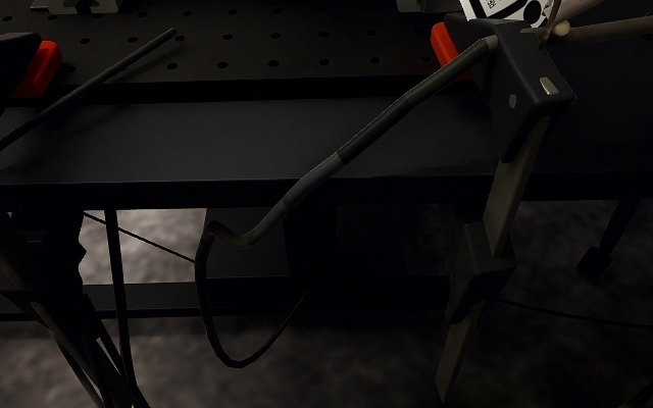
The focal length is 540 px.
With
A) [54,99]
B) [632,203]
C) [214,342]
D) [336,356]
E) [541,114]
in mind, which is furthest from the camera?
[632,203]

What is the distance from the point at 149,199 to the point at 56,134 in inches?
2.41

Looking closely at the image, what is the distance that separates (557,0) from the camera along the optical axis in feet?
0.590

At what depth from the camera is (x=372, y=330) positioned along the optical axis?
3.425 ft

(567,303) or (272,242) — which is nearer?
(272,242)

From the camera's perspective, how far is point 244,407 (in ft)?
3.120

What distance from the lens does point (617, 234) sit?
106.1 cm

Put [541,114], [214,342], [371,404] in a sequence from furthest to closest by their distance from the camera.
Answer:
[371,404] → [214,342] → [541,114]

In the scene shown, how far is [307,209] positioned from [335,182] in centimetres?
53.0

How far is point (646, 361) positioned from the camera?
990 millimetres

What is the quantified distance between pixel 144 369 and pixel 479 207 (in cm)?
89.9

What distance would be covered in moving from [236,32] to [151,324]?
0.886m

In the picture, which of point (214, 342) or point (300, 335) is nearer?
point (214, 342)

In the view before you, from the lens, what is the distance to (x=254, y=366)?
100.1 centimetres

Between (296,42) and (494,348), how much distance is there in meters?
0.874

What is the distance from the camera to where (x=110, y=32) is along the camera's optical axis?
11.80 inches

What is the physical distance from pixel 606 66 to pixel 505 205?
0.120 metres

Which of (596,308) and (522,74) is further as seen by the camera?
(596,308)

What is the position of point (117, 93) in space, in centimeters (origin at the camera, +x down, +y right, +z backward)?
(-5.6, -10.5, -27.3)

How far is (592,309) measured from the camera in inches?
41.89

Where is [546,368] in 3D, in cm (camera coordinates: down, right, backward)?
(30.1, 40.1, -98.6)

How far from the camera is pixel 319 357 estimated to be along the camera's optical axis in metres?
1.010

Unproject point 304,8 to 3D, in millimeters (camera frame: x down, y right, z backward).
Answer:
(-113, -13, -312)
